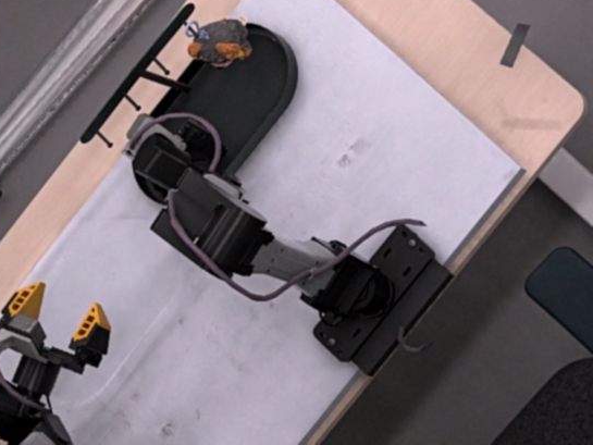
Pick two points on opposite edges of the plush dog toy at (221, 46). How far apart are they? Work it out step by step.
Physical size ≈ 6.5 cm
Edges: (213, 22), (228, 65)
Size in pixels = √((228 − 213)² + (65 − 22)²) = 46 px
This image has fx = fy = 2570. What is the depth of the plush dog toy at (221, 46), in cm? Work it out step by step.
Depth = focal length × physical size ÷ size in pixels = 2570 × 6.5 ÷ 46 = 363.2 cm
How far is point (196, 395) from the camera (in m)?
3.629
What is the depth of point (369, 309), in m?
3.462
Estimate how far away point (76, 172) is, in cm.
380.9
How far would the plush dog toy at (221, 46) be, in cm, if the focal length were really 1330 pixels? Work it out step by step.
Depth = focal length × physical size ÷ size in pixels = 1330 × 6.5 ÷ 46 = 187.9 cm
